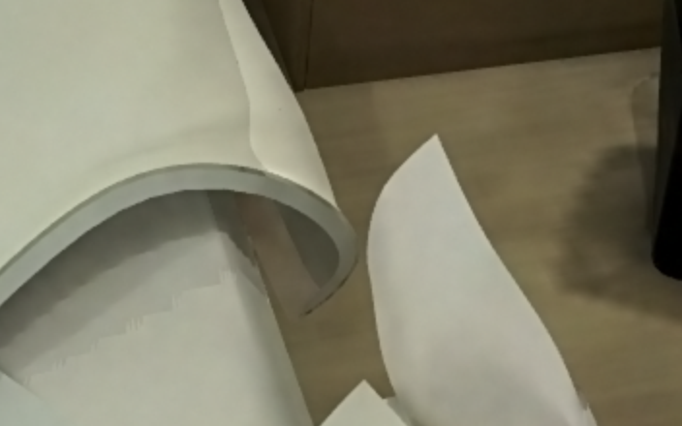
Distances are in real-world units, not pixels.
dist point 305,153 to point 76,182? ~34 cm
How far away from the viewer does point 76,182 sit? ~177 cm
Is point 407,165 at a shallower depth than point 336,361? Write 1 for yes and 0 for no. 1
what depth is point 225,130 at ~188 cm
Between point 343,339 and point 336,361, what's the distance? ~5 cm
In terms of depth, which comes first from the camera: point 305,153 or point 343,339? Point 305,153
How much distance separates the camera from point 469,252? ~143 cm
